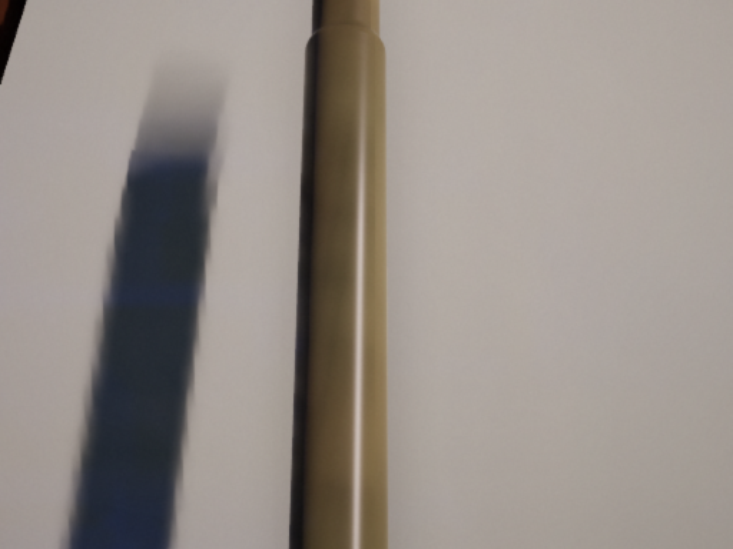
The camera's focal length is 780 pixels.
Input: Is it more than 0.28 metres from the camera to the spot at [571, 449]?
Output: no
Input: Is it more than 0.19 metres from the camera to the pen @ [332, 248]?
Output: no
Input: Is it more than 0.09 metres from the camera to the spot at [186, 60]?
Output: yes
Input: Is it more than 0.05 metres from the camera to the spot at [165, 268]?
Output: yes
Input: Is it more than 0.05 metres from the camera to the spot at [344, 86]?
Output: yes
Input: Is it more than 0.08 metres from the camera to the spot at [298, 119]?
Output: yes
